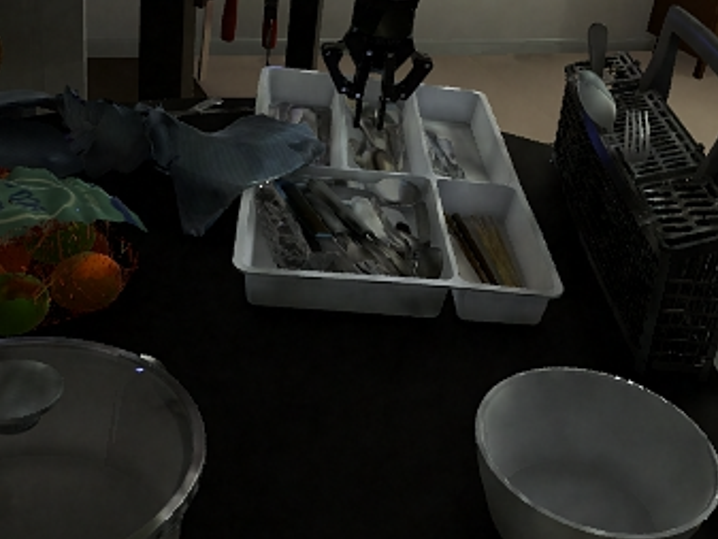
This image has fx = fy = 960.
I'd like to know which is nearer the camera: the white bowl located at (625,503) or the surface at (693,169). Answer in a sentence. The white bowl located at (625,503) is closest.
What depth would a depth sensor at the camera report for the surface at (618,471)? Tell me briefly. Somewhere near 689 millimeters.
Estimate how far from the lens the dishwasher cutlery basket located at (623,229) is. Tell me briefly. Looks like 873 millimeters.
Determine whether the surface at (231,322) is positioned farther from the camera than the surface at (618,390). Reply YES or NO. YES
